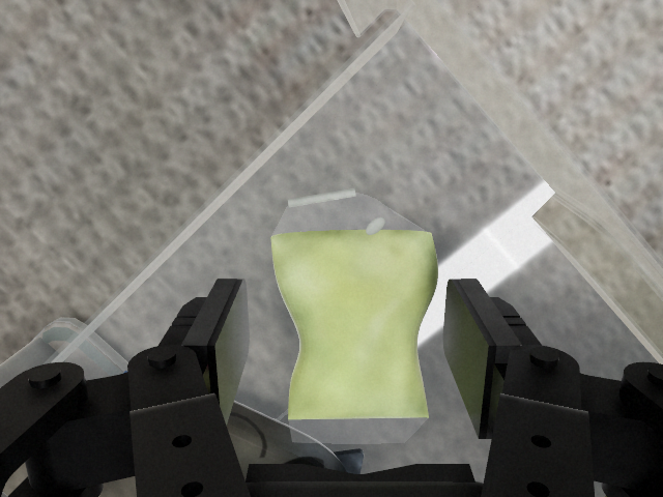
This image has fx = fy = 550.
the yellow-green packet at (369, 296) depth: 13.6 centimetres
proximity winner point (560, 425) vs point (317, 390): point (560, 425)
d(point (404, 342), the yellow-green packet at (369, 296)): 1.6 centimetres
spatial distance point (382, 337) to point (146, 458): 7.9 centimetres
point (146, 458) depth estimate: 6.8 centimetres
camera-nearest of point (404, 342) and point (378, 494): point (378, 494)
